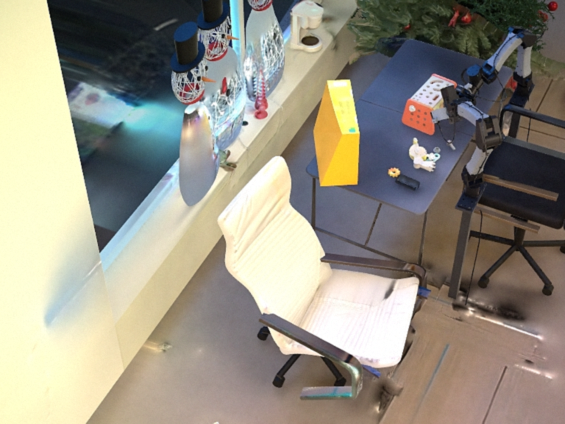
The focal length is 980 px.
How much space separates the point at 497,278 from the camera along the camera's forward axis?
497.1cm

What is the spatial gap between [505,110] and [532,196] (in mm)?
490

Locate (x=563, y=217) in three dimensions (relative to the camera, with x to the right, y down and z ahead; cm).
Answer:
(129.4, 2.5, 450.6)

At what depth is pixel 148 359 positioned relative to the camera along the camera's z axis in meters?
4.635

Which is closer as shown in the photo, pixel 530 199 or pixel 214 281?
pixel 530 199

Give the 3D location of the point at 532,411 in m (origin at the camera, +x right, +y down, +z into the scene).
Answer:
(1.124, 0.899, 4.410)

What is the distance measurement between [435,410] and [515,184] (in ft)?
3.545

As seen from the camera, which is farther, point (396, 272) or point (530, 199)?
point (396, 272)

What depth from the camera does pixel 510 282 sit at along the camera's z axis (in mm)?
4953

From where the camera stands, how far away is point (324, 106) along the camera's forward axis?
14.943 ft

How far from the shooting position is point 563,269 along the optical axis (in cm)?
500.9

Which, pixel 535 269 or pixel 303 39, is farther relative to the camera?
pixel 303 39

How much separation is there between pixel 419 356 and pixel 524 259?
86.1 centimetres

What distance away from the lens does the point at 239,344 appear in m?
4.694

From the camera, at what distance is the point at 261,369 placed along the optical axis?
4590 mm

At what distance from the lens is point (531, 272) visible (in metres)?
4.997

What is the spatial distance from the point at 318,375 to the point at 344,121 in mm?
1193
